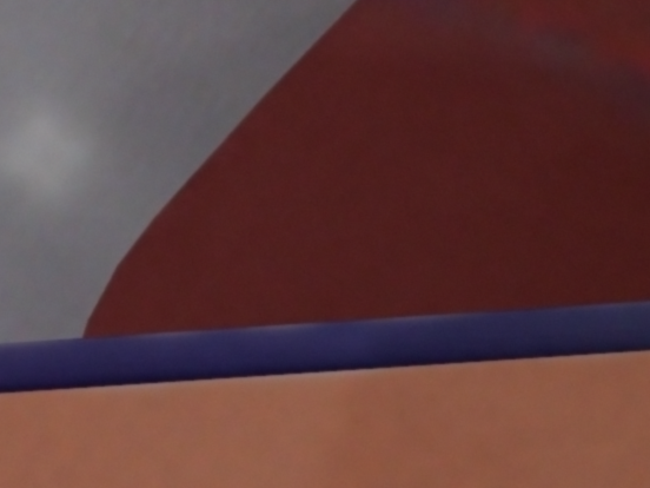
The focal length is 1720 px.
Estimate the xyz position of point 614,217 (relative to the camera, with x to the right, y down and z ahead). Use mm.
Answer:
(86, -8, 510)

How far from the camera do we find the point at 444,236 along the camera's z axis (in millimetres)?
521

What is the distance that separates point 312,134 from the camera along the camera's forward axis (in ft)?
1.778

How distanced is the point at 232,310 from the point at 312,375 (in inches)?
13.87

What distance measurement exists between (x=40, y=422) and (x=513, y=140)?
353 mm

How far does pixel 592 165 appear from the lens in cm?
51.6

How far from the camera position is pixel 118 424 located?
184 millimetres

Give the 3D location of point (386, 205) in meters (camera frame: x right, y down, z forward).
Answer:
(0.019, -0.012, 0.528)

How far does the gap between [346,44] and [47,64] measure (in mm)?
544

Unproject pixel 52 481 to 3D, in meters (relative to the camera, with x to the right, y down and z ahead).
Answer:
(-0.029, 0.025, 0.184)

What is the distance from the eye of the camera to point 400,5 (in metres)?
0.548

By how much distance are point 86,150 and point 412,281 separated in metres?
0.551

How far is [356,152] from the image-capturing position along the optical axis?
536 mm

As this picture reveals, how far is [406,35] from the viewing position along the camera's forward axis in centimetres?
54.4

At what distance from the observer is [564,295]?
0.507 metres

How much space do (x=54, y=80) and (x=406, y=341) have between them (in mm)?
897

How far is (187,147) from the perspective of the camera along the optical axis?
1025mm
